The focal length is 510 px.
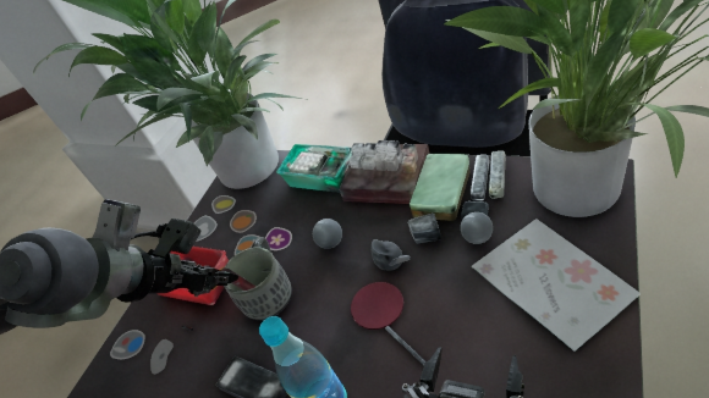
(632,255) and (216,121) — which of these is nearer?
(632,255)

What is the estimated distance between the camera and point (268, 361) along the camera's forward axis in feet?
2.77

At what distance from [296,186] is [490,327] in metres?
0.53

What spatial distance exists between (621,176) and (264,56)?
732mm

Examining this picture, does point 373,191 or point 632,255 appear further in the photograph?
point 373,191

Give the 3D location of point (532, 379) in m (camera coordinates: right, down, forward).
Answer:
(0.250, 0.253, 0.714)

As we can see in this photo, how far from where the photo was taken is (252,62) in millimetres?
1087

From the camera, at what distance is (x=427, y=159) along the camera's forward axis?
40.06 inches

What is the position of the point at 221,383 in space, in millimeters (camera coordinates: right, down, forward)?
(-210, 294, 819)

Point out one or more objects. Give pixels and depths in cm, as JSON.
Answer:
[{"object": "potted plant", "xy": [581, 136], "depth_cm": 81.5}, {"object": "white printed leaflet", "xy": [584, 299], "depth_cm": 76.8}, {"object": "green tray", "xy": [287, 162], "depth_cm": 112.5}, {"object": "brown flat case", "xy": [364, 184], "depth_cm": 102.0}]

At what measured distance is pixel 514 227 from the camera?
2.955ft

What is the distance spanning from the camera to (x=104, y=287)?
0.60 m

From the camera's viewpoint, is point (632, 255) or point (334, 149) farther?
point (334, 149)

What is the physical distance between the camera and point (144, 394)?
86.4cm

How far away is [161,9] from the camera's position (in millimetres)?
861

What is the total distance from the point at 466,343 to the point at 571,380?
15.3cm

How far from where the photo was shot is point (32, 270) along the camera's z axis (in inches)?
20.62

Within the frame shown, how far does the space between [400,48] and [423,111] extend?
17.7 cm
